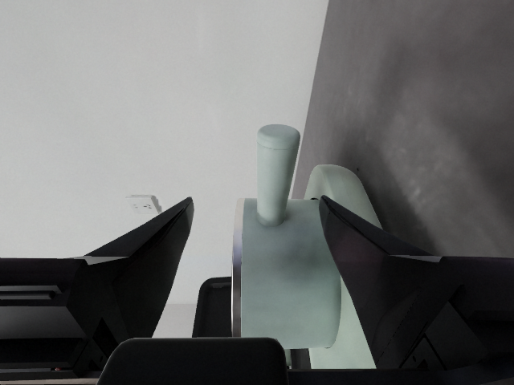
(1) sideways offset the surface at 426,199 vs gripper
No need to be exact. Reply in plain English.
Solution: 12 centimeters to the right, roughly.
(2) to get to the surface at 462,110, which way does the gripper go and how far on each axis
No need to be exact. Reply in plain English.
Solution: Travel 13 centimeters to the right, 5 centimeters up and 3 centimeters forward.
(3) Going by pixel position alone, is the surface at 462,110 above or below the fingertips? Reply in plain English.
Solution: In the image, the surface at 462,110 is above the fingertips.
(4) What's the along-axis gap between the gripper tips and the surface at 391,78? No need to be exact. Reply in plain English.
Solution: About 12 centimeters.
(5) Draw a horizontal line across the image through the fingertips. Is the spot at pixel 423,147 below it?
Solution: No.
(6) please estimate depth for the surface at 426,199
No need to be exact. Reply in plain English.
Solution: That's 16 centimeters.
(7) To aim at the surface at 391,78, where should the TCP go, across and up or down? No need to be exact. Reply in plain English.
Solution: The offset is 13 centimeters to the right and 6 centimeters up.
